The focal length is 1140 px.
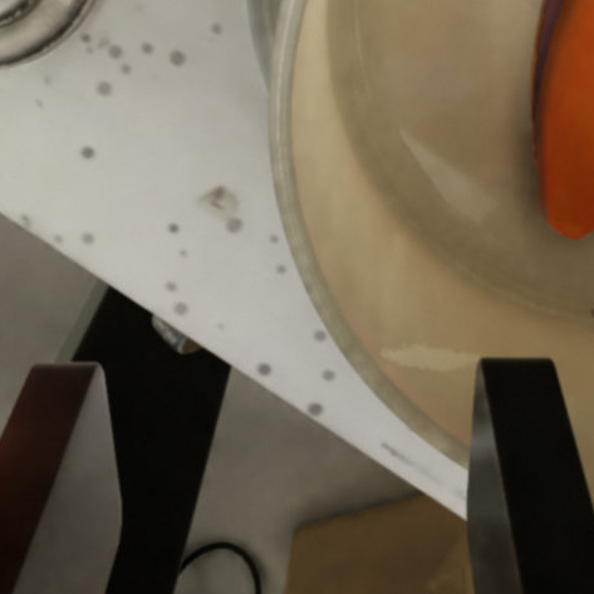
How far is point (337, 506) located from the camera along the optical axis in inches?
38.53

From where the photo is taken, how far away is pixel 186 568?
1.022 meters

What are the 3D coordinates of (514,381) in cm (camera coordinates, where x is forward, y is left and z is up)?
(10.3, -2.0, -0.7)

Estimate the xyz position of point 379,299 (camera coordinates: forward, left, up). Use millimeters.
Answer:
(172, -13, 0)

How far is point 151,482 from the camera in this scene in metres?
0.510

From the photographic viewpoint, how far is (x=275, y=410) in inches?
36.95

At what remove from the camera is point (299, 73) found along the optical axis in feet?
0.484

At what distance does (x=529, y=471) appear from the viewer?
0.093m

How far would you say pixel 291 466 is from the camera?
963mm

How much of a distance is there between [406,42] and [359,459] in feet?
2.568

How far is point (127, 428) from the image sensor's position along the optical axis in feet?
1.729

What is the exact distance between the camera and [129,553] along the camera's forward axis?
0.472 metres

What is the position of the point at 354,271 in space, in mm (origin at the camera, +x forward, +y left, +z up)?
(167, -9, 4)
